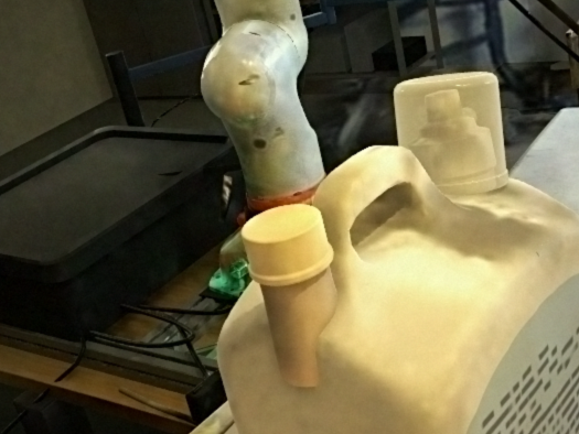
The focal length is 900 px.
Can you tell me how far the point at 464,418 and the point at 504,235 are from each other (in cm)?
10.9

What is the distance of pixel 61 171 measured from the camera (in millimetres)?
1562

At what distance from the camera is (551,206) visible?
0.528 meters

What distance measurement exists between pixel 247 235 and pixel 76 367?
3.119ft

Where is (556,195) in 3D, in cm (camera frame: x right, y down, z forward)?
(33.7, -2.7, 114.7)

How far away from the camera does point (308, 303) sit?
432 mm

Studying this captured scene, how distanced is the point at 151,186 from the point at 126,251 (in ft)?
0.471

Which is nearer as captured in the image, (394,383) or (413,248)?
(394,383)

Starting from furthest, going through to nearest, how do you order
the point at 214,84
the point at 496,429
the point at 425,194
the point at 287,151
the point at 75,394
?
the point at 75,394
the point at 287,151
the point at 214,84
the point at 425,194
the point at 496,429

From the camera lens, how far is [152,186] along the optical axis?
140.9 centimetres

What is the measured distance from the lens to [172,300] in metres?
1.435

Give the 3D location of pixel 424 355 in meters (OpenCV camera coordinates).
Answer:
(0.064, 0.066, 0.426)

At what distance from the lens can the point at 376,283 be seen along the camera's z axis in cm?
45.4

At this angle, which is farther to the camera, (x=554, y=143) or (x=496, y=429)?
(x=554, y=143)

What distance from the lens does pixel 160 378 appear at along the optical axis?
3.955 feet

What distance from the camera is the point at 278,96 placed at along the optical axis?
43.12 inches

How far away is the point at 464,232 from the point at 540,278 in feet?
0.152

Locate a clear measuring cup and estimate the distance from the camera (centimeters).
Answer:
(433, 128), 52.4 centimeters
